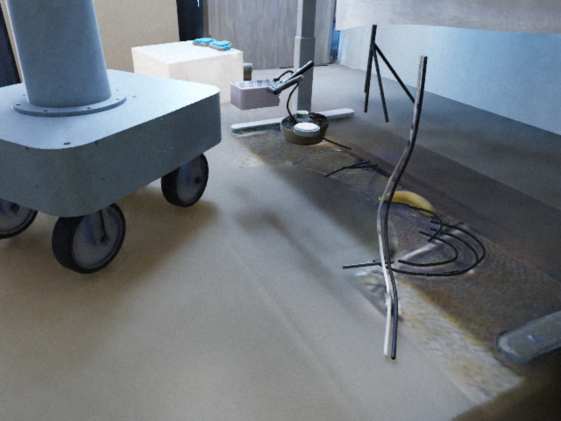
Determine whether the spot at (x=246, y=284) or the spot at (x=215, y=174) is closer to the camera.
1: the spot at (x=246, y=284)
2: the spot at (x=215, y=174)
1: the spot at (x=246, y=284)
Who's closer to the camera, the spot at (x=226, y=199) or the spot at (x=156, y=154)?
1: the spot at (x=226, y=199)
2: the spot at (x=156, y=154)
2: the spot at (x=156, y=154)
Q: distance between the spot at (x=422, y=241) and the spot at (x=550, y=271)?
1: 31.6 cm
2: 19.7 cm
1: 31.6 cm
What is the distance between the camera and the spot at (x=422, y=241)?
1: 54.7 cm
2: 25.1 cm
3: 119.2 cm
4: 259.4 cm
3: 119.2 cm
